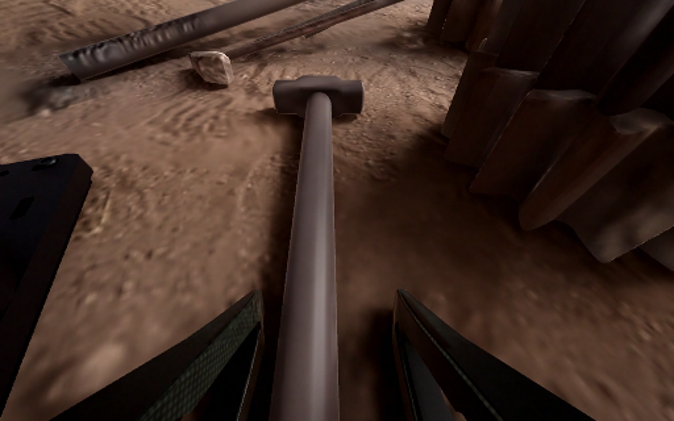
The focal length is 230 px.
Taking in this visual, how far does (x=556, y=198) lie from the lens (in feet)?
0.359

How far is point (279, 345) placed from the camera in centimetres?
7.7

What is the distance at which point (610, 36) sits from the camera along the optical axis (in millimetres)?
94

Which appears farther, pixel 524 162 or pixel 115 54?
pixel 115 54

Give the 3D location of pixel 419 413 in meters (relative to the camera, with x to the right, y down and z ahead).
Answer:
(0.025, 0.062, 0.072)

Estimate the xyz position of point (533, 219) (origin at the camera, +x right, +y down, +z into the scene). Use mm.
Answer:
(102, 4, 122)

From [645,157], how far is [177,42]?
1.237 feet

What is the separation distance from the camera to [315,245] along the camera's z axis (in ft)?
0.315

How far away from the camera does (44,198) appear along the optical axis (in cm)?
11.8

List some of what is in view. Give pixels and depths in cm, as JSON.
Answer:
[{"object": "long thin metal rod", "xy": [108, 54], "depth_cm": 22.7}, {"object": "large dark gear", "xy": [618, 196], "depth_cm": 10.9}, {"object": "small stone", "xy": [220, 69], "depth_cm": 23.1}, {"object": "dark grey hammer", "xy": [312, 400], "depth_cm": 6.4}]

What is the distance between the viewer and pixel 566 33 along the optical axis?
94 mm

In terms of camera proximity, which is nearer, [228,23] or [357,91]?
[357,91]

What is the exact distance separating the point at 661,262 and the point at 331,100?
0.217 m

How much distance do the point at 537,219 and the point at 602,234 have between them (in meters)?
0.028

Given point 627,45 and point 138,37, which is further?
point 138,37

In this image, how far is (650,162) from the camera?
0.097 meters

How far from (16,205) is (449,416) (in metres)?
0.205

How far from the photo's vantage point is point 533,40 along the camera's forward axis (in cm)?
11.6
